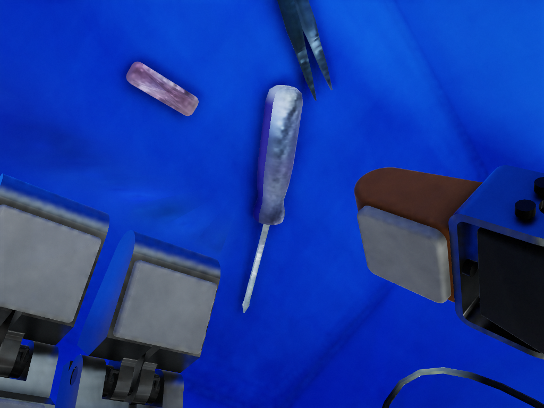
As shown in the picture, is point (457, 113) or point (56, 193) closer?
point (56, 193)

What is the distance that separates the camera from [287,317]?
46.4cm

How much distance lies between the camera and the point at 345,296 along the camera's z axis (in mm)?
494

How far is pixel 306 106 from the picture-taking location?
1.232 ft

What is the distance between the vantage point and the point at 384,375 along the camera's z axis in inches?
18.81

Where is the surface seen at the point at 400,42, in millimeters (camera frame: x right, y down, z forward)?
(102, -128, 395)

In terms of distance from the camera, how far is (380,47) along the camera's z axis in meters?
0.387

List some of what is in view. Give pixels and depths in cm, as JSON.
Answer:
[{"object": "small mauve bar", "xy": [159, 84], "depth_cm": 30.4}, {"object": "screwdriver", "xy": [281, 114], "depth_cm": 34.0}, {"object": "dark cord", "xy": [393, 395], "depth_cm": 29.9}]

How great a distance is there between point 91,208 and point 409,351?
16.05 inches

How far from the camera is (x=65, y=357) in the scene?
33.4cm

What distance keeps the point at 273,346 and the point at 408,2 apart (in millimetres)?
317

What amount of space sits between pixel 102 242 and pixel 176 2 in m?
0.209

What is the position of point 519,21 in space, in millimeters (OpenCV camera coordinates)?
(150, -111, 302)

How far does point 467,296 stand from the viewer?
0.122 meters

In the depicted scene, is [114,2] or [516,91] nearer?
[114,2]

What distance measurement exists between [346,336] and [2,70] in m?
0.394

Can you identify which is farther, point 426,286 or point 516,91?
point 516,91

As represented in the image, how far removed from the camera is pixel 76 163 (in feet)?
1.009
